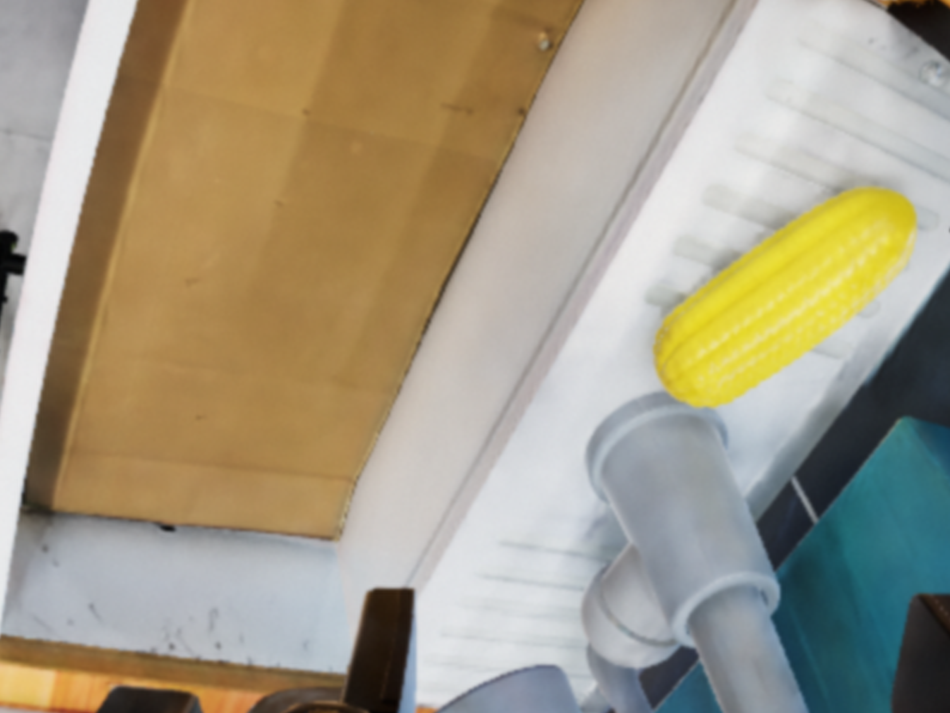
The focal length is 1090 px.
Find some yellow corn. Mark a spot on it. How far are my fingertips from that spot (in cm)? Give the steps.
Where the fingertips would meet: pixel (655, 623), depth ≈ 16.9 cm
Yellow corn: pixel (750, 312), depth ≈ 30.3 cm
Ahead = object depth - fingertip depth = 30.3 - 16.9 = 13.4 cm
Right of the fingertips ≈ 5.3 cm
Down from the fingertips ≈ -7.0 cm
Total distance = sqrt(ahead^2 + right^2 + down^2) = sqrt(13.4^2 + 5.3^2 + (-7.0)^2) = 16.0 cm
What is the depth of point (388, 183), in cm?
38.7
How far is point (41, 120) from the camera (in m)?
0.798
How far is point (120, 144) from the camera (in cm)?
34.9
